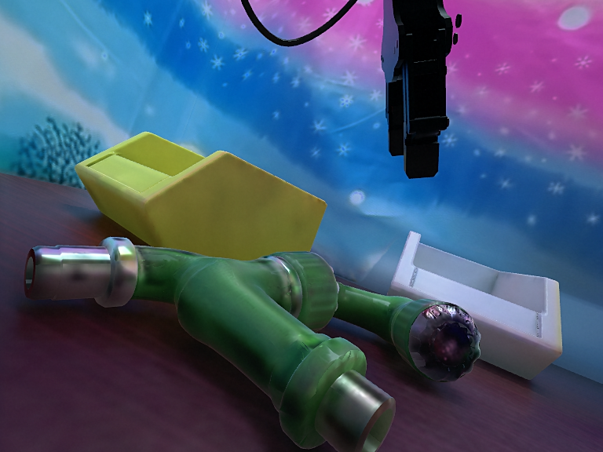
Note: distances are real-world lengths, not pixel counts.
the point at (118, 213)–the point at (431, 337) distance - 22.2 centimetres
the point at (208, 216)–the green faucet located at (429, 340) distance - 15.6 centimetres
the point at (89, 178)–the point at (341, 449) distance - 25.5 centimetres
the point at (154, 300)–the point at (34, 298) distance - 3.6 centimetres
camera-to-green faucet located at (429, 340) distance - 15.6 centimetres
the point at (89, 178) camera range - 24.6 centimetres
